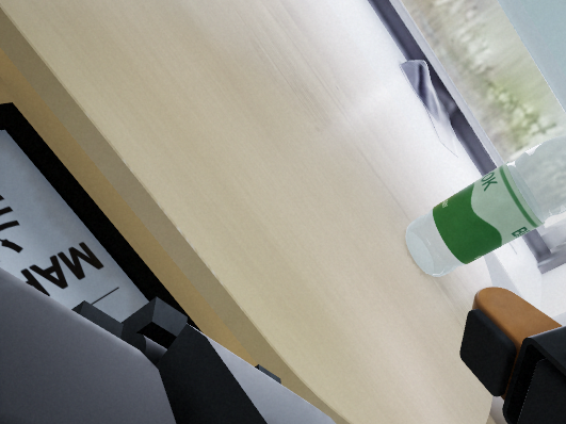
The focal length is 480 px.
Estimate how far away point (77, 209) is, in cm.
31.3
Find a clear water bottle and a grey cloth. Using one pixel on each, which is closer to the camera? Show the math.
Clear water bottle: at (506, 196), depth: about 39.8 cm
Grey cloth: at (417, 74), depth: about 110.0 cm
Depths: 39.8 < 110.0
Closer: clear water bottle
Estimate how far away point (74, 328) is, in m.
0.038
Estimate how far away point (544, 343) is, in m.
0.132
